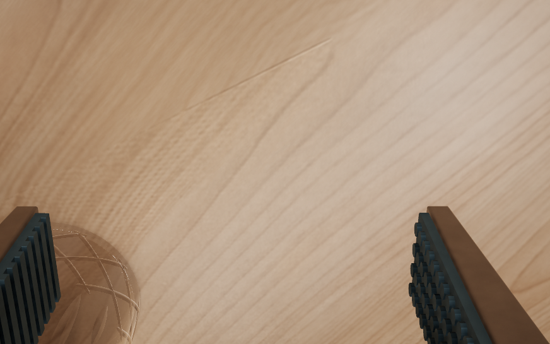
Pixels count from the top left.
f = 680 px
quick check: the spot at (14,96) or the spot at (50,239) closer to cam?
The spot at (50,239)
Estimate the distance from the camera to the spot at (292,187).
~27.3cm
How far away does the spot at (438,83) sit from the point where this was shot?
~25.7cm
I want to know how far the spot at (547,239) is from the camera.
~28.0cm
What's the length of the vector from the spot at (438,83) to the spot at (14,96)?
~16.1cm
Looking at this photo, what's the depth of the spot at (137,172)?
~27.2cm
